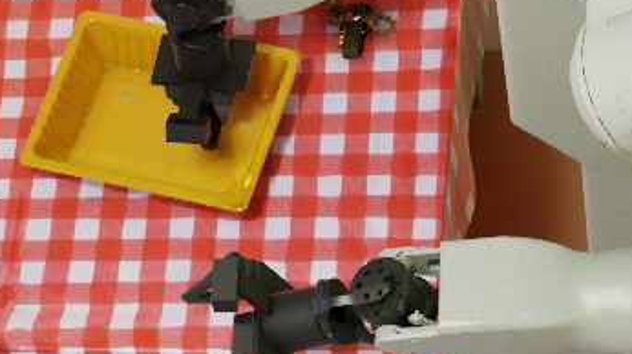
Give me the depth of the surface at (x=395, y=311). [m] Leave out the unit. 2.53
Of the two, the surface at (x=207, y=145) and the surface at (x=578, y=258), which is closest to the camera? surface at (x=578, y=258)
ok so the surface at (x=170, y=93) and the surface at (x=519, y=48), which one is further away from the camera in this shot surface at (x=170, y=93)
